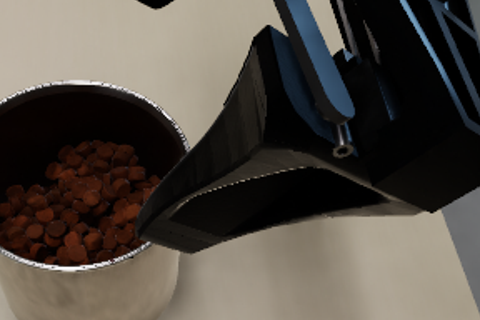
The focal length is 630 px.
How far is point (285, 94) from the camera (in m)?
0.112
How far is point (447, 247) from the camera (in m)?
0.314
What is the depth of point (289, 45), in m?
0.121
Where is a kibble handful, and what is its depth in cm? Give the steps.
Position in the image: (89, 179)
Edge pixels: (63, 196), (127, 145)
Size in the image = √((127 - 63)² + (196 - 145)²) = 82 px
Real size ≈ 3.4 cm
Distance from the camera = focal length × real size / size in the image = 630 × 3.4 / 82 = 26.1 cm
